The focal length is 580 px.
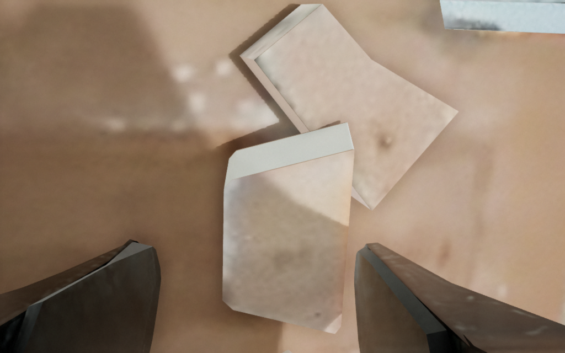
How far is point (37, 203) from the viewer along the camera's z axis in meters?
0.12

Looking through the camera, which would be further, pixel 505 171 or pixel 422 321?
pixel 505 171

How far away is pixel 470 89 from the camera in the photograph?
14.6 centimetres

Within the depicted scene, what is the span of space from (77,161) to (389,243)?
3.12 inches

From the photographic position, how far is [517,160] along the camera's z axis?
0.16 meters

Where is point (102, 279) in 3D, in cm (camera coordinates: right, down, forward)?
(-2.7, 1.5, 8.6)

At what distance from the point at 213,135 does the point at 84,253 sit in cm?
3.8

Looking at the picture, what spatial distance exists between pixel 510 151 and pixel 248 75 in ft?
0.25

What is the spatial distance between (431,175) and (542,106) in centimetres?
3.6

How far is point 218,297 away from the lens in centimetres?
14.0

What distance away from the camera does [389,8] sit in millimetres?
133

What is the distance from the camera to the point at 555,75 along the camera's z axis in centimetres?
15.2

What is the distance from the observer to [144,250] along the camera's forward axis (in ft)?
0.36

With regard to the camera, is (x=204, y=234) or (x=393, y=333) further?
(x=204, y=234)

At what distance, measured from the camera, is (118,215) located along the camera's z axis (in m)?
0.13

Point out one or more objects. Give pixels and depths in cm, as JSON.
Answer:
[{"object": "light-brown offcut", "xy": [359, 93], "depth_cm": 12.3}]

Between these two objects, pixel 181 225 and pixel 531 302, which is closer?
pixel 181 225

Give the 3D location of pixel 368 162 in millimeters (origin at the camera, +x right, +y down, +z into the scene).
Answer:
(19, -3, 128)
